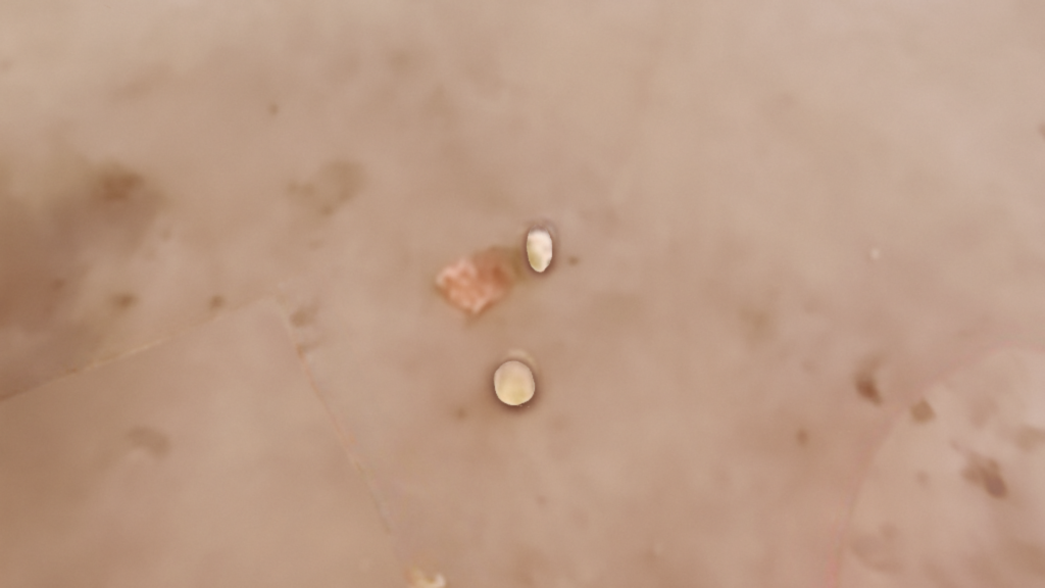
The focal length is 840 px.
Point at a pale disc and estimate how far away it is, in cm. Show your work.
Position in the image: (519, 380)
Edge pixels: (507, 362), (520, 404)
Size in pixels = sqrt((520 - 507)**2 + (404 - 362)**2) = 44 px
Actual size ~ 4.0 cm
Distance from the camera = focal length * actual size / size in pixels = 840 * 4.0 / 44 = 76.4 cm
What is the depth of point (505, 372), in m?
0.721
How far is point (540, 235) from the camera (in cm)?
78.2
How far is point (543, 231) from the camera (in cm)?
78.6
